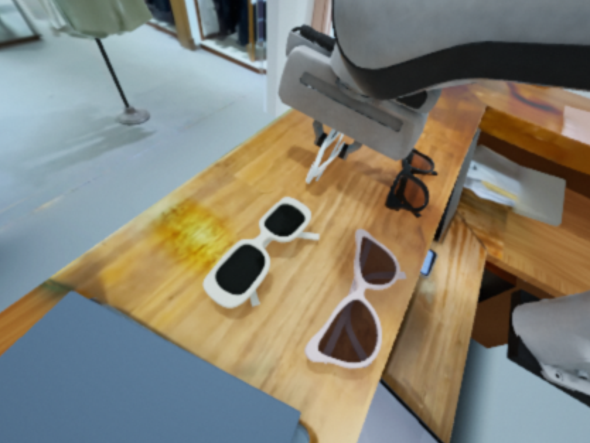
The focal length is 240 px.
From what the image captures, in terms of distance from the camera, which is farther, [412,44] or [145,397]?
[145,397]

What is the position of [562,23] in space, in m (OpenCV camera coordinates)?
(0.094, -0.069, 0.086)

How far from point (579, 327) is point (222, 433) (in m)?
0.593

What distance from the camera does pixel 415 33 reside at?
4.63 inches

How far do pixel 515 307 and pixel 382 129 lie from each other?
1.757 ft

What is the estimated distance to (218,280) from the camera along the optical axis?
9.38 inches

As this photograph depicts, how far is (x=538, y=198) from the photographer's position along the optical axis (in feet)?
2.505

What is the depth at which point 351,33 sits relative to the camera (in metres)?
0.140

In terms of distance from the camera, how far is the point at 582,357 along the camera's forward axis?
1.288 feet

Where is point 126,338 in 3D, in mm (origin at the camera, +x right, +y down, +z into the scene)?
(-143, 100, 197)

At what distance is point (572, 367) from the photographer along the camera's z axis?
0.419 metres

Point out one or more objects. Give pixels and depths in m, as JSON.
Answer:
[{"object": "pink cat eye sunglasses", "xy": [354, 344], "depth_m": 0.213}, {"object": "black cat eye sunglasses", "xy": [403, 187], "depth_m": 0.349}, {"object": "white rectangular sunglasses", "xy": [314, 173], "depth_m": 0.337}, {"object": "cream rectangular sunglasses", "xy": [276, 222], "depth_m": 0.284}, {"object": "papers", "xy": [518, 184], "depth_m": 0.783}]

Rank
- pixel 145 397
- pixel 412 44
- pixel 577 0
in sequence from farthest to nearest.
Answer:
pixel 145 397 → pixel 412 44 → pixel 577 0

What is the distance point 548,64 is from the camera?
0.093 metres

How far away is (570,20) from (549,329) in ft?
1.941

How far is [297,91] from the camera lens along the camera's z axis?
328 millimetres

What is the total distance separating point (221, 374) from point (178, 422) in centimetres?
4.0

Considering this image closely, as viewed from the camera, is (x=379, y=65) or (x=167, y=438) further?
(x=167, y=438)
